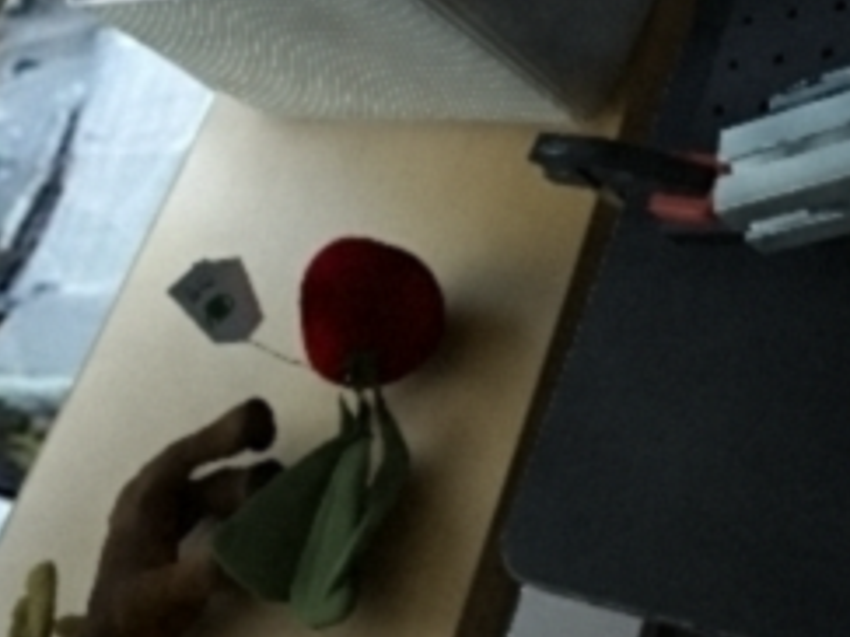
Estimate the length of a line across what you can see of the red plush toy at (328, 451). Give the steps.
Actual size ≈ 17.6 cm
Edge pixels: (276, 601), (399, 249)
Apparent size = √((399 − 276)² + (601 − 249)²) = 373 px
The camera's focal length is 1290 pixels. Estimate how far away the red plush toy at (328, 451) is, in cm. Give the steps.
Depth = focal length × actual size ÷ apparent size = 1290 × 17.6 ÷ 373 = 60.9 cm
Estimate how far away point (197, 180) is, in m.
0.952
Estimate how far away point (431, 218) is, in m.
0.740
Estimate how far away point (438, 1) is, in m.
0.617
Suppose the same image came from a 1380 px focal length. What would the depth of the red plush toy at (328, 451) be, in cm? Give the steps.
Depth = focal length × actual size ÷ apparent size = 1380 × 17.6 ÷ 373 = 65.1 cm
